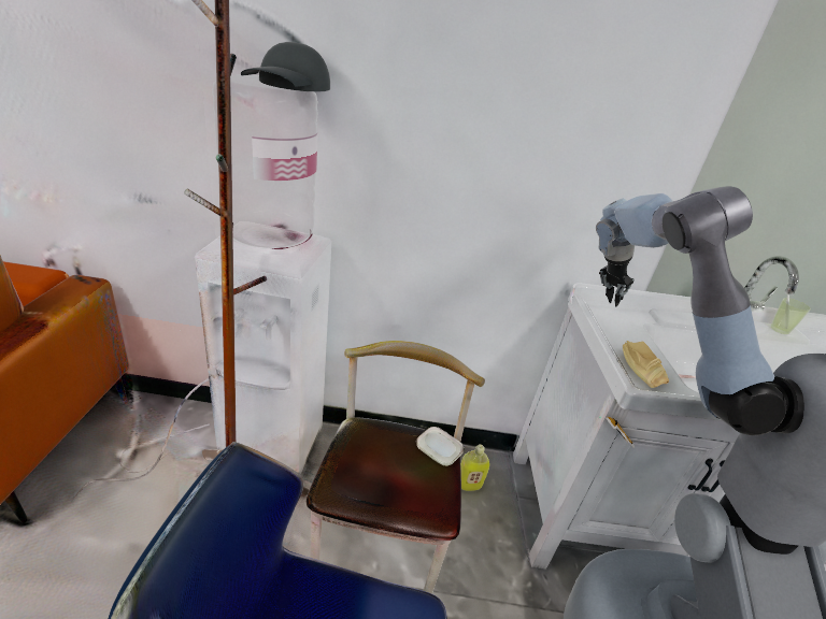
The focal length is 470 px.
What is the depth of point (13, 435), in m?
1.342
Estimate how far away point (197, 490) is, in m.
0.724
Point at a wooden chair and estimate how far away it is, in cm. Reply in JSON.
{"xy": [425, 500], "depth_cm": 122.4}
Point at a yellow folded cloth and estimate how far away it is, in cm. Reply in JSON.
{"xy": [632, 350], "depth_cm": 126.2}
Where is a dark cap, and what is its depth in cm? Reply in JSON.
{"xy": [286, 59], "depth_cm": 112.5}
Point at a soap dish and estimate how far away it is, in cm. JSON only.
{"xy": [450, 461], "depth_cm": 133.9}
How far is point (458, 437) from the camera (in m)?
1.422
